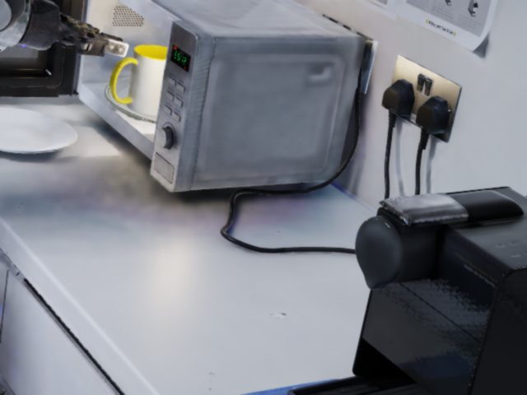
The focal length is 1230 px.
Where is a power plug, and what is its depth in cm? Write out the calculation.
Position in the image: (404, 101)
Edges: (383, 107), (414, 97)
Size in the image = sqrt((414 - 383)**2 + (107 - 97)**2) = 33 px
Physical size ~ 5.0 cm
Depth = focal length * physical size / size in the image = 1230 * 5.0 / 33 = 186.4 cm
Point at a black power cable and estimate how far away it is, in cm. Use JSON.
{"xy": [284, 249], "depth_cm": 168.9}
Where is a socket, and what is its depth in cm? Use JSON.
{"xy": [410, 67], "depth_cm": 179.7}
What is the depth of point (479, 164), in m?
1.695
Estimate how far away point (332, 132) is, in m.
1.887
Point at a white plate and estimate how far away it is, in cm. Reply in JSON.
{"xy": [39, 135], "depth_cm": 193.0}
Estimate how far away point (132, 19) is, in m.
2.109
